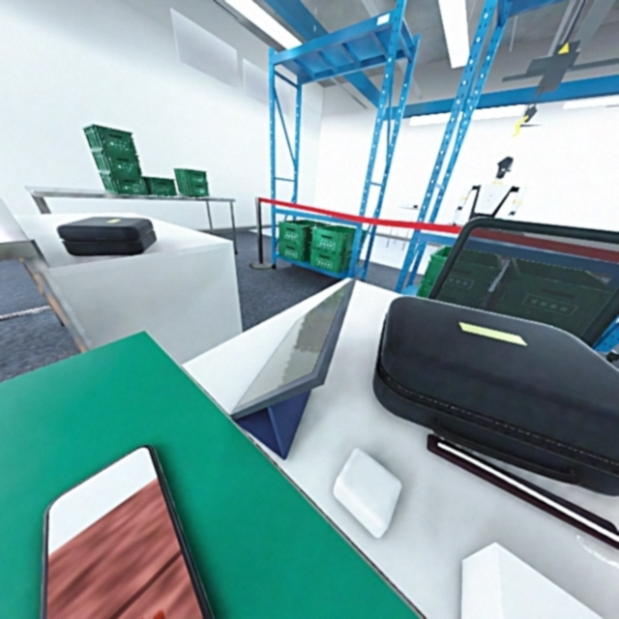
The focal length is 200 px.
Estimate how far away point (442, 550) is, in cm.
16.1
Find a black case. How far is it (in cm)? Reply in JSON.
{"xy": [569, 408], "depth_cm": 17.9}
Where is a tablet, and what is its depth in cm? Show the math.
Pixel: (289, 365)
Opposite edges: (256, 438), (348, 309)
Apparent size = √((348 − 256)² + (438 − 309)²) = 158 px
Physical size ≈ 17.8 cm
Distance = focal length × physical size ÷ apparent size = 200 × 17.8 ÷ 158 = 22.5 cm
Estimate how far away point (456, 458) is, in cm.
21.2
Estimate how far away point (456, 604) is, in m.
0.140
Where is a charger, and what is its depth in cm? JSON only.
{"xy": [369, 501], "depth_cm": 16.2}
